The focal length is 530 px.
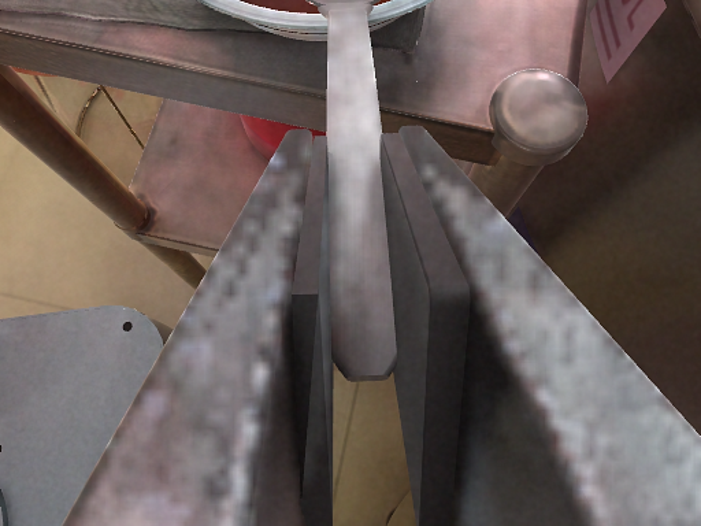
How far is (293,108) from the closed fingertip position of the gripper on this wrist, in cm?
20.7

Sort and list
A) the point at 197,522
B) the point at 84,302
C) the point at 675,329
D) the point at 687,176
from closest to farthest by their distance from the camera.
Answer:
the point at 197,522 < the point at 687,176 < the point at 675,329 < the point at 84,302

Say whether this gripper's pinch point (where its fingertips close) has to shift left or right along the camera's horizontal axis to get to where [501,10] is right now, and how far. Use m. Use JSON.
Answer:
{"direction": "right", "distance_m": 0.079}

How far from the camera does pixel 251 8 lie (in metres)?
0.21

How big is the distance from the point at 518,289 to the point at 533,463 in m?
0.01

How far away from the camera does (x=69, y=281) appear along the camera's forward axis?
1044 mm

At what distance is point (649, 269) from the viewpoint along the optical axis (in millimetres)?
325

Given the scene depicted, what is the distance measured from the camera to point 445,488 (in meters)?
0.05

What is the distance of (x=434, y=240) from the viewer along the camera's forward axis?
1.90 inches

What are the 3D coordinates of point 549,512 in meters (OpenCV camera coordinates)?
(0.009, 0.012, 0.025)

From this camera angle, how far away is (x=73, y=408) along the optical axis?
646 mm

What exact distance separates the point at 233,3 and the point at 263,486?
22.4cm

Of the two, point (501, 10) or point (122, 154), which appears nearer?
point (501, 10)

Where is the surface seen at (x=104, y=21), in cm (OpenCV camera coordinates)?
(-12.7, -12.4, 27.6)

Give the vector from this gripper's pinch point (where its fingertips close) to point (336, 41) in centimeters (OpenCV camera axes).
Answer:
(-0.4, -3.7, 1.7)

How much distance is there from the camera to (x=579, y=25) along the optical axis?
0.918 feet

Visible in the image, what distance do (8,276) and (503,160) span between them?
1.07m

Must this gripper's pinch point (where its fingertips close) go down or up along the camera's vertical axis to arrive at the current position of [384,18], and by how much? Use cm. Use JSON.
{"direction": "up", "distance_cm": 8.9}

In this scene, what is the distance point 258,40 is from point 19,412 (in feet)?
1.93

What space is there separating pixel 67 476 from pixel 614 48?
27.00 inches

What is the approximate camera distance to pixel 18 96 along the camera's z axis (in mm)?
377

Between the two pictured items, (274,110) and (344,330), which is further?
(274,110)

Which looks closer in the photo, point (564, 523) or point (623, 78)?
point (564, 523)

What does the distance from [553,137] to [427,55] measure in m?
0.08

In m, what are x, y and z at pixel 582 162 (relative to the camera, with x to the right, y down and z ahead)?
(0.150, -0.065, 0.346)

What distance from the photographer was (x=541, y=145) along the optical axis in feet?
0.84

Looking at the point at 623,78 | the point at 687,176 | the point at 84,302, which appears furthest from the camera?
the point at 84,302
